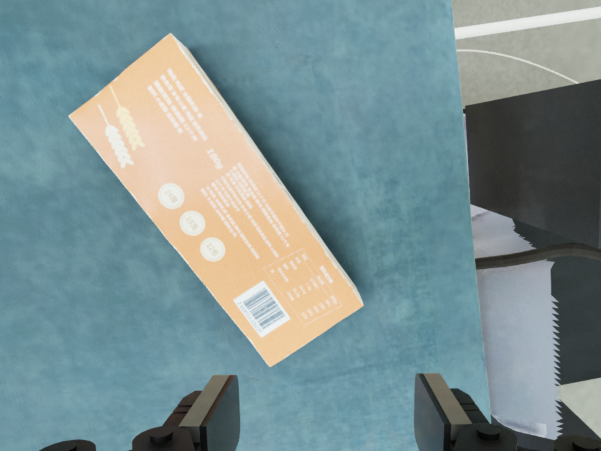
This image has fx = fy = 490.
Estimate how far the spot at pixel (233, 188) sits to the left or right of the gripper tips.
0.066 m to the left

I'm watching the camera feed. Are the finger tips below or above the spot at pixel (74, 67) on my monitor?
below

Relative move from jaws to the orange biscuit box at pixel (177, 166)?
0.102 m to the left / 0.082 m up / 0.203 m forward

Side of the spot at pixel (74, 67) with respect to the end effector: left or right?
left

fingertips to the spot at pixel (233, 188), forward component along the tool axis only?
~0.208 m

